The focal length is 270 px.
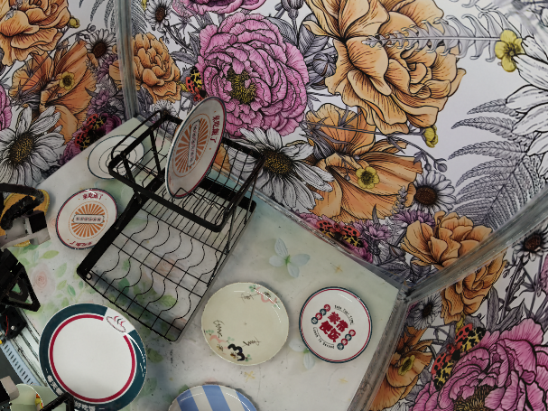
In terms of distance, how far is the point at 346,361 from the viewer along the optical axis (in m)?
0.551

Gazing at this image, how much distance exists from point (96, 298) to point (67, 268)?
0.122 m

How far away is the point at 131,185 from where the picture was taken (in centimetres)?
45.6

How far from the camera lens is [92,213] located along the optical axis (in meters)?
0.643

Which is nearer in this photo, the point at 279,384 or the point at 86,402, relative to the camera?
the point at 86,402

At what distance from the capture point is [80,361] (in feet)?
1.058

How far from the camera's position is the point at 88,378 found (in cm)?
31.7

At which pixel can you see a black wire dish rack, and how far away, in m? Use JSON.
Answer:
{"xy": [82, 267], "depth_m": 0.506}

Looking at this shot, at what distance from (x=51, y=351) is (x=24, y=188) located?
0.937 feet

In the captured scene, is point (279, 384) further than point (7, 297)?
Yes

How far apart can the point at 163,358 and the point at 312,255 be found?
1.527ft

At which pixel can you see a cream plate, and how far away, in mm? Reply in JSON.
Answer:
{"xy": [236, 333], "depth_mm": 561}

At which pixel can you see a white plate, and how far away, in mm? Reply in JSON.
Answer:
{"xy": [97, 365], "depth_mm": 340}

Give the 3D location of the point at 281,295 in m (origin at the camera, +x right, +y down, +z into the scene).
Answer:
(0.018, 0.224, 0.646)

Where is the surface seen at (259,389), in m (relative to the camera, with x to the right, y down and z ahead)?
(-0.032, 0.407, 0.503)

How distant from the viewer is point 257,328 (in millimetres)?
579

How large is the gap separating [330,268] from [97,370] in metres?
0.609

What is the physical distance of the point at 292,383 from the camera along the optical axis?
524 mm

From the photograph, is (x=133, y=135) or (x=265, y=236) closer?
(x=265, y=236)

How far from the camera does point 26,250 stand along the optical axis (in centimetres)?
52.7
